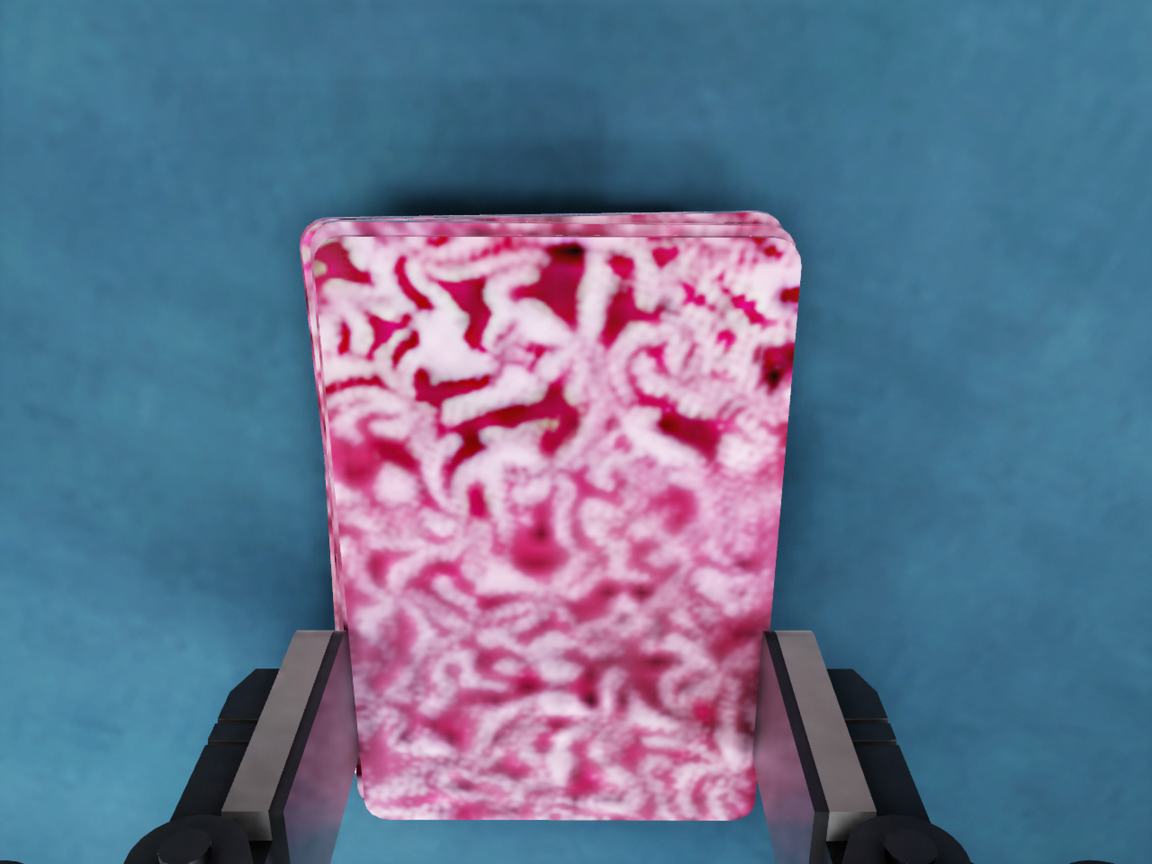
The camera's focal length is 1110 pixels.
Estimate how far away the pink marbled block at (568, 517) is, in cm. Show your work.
True span ~ 5.8 cm
Edges: (332, 521), (779, 515)
Span in pixels = sqrt((779 - 332)**2 + (521 - 515)**2) = 447 px
Distance = focal length * true span / span in pixels = 1110 * 5.8 / 447 = 14.4 cm
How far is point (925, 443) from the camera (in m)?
0.165
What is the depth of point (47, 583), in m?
0.174
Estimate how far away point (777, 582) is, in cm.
17.4
